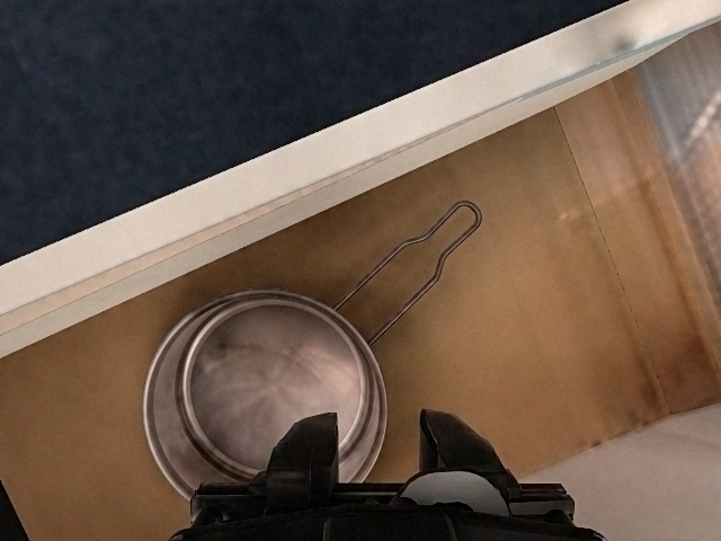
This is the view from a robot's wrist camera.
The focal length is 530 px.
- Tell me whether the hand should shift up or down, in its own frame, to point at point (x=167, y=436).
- It's down.
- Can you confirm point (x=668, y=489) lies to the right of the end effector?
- yes
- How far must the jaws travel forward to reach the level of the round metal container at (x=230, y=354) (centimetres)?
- Close to 5.3 cm.
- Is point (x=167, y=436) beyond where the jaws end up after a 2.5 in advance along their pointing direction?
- no
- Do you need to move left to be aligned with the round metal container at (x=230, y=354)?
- yes
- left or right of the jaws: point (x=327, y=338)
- Pretty sure it's left.
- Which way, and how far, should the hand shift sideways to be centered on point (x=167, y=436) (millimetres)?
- Roughly 87 mm to the left for point (x=167, y=436).
